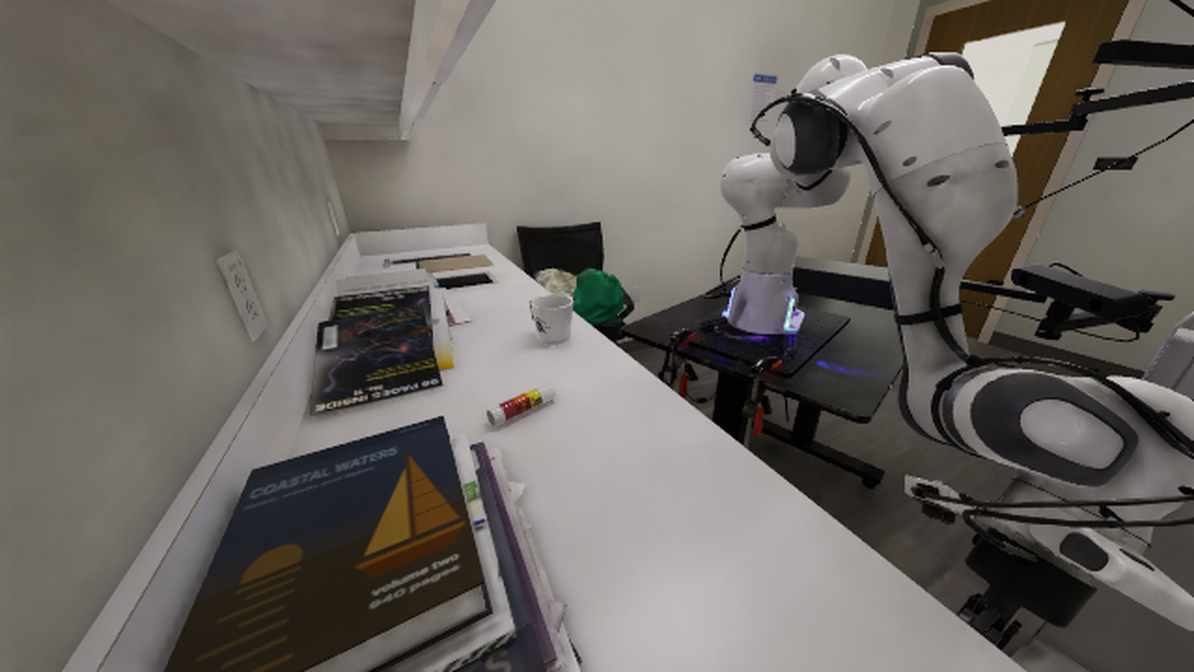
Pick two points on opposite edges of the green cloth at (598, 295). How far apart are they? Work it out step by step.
Actual span ~ 23.7 cm
Edges: (598, 271), (598, 322)
Span in pixels = 322 - 271 = 51 px
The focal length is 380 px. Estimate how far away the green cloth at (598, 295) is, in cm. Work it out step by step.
Depth = focal length * actual span / span in pixels = 380 * 23.7 / 51 = 176.6 cm
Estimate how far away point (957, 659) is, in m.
0.302
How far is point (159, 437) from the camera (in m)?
0.330
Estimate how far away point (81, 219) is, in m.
0.299
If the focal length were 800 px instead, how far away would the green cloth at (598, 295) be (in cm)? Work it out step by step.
Depth = focal length * actual span / span in pixels = 800 * 23.7 / 51 = 371.8 cm
